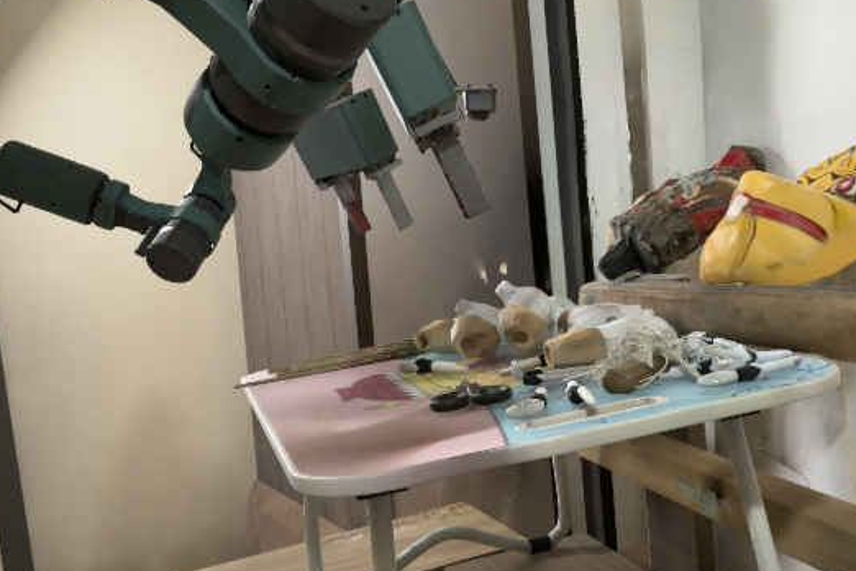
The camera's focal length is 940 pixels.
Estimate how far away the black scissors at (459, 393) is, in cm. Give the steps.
True size ≈ 6.1 cm
Edge pixels: (429, 399), (509, 385)
Size in the image = √((509 − 429)² + (399 − 385)²) = 81 px
Depth = focal length × true size / size in the image = 940 × 6.1 / 81 = 70.8 cm
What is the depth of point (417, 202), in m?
1.568
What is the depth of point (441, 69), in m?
0.664
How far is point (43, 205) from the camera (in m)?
1.086
